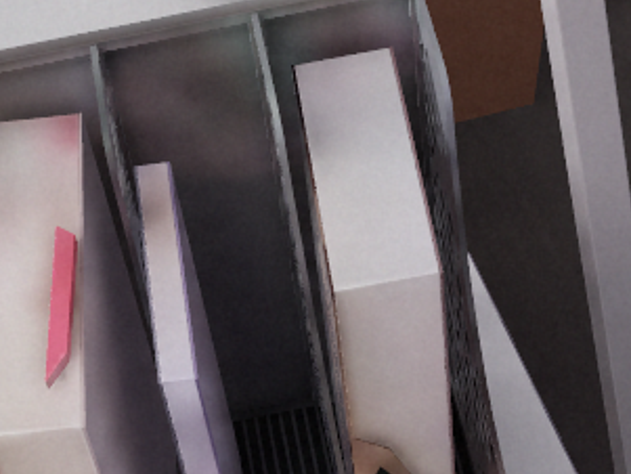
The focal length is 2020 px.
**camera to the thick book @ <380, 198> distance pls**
Around 88.1cm.

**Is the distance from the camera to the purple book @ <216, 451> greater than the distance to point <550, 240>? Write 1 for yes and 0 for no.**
0

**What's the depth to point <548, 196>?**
Its depth is about 219.8cm.

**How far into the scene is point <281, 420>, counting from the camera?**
Depth: 114.2cm.

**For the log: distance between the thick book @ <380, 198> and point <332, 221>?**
Just about 2.4cm.

